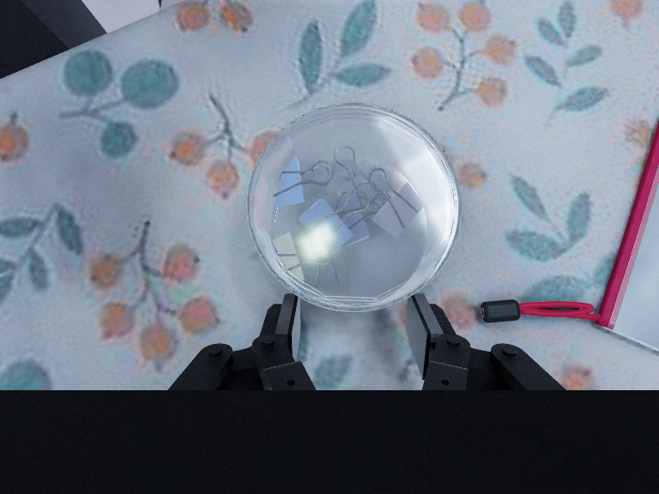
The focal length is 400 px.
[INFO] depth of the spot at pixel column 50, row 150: 23.8 cm.
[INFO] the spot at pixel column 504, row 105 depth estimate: 24.3 cm.
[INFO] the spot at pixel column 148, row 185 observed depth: 23.4 cm.
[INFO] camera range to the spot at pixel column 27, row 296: 22.4 cm.
